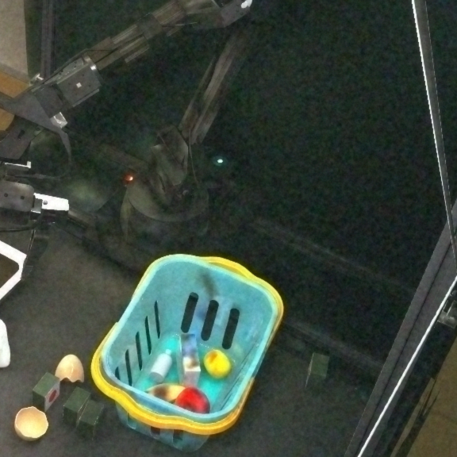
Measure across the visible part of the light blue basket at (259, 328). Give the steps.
Actual size ≈ 26.6 cm
Edge pixels: (145, 433), (223, 257)
Apparent size = sqrt((223 - 145)^2 + (433 - 257)^2) = 193 px
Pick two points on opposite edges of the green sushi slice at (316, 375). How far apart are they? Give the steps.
Actual size ≈ 4.9 cm
Edge pixels: (313, 389), (321, 354)
Apparent size = sqrt((321 - 313)^2 + (389 - 354)^2) = 36 px
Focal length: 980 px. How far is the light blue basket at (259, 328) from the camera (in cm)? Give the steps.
Depth = focal length * actual size / apparent size = 980 * 26.6 / 193 = 135.1 cm
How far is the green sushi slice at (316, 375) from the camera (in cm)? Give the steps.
Depth = focal length * actual size / apparent size = 980 * 4.9 / 36 = 133.4 cm
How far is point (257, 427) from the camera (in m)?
1.304
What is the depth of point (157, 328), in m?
1.417
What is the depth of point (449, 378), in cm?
234.7
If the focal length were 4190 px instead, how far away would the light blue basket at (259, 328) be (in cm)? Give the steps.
Depth = focal length * actual size / apparent size = 4190 * 26.6 / 193 = 577.5 cm
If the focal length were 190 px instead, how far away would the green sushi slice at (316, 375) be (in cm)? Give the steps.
Depth = focal length * actual size / apparent size = 190 * 4.9 / 36 = 25.9 cm
